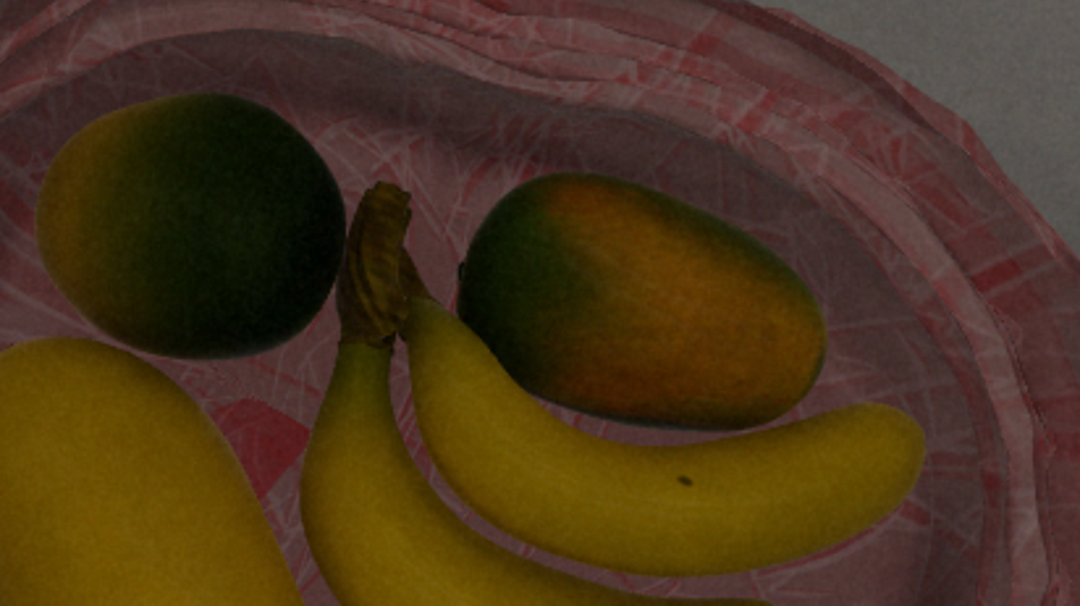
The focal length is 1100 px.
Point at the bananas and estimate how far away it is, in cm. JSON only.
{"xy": [834, 465], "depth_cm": 30.3}
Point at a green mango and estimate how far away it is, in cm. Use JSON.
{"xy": [242, 211], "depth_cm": 27.9}
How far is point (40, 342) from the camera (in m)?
0.28
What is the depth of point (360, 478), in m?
0.29
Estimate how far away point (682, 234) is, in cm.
30.6
